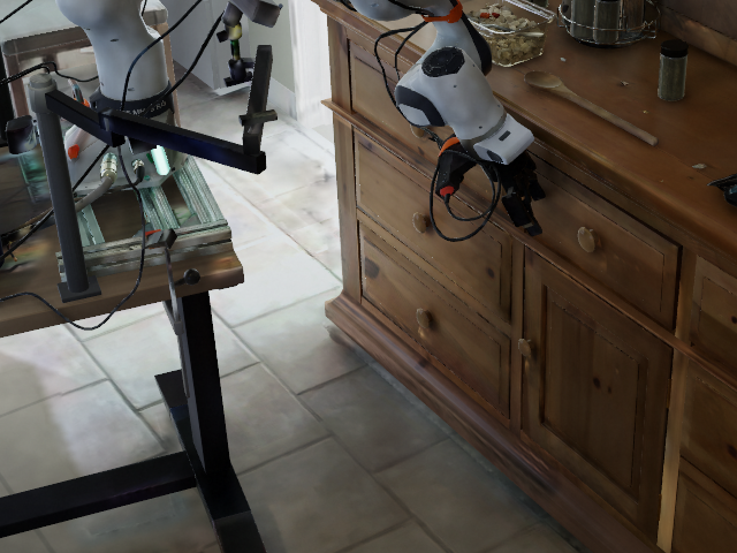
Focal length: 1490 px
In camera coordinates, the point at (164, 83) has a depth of 2.4 m.
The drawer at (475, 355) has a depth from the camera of 2.9 m.
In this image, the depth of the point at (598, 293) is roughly 2.5 m.
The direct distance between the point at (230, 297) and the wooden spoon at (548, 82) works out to 1.3 m.
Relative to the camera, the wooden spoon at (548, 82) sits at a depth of 2.5 m.
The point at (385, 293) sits 3.2 m from the camera.
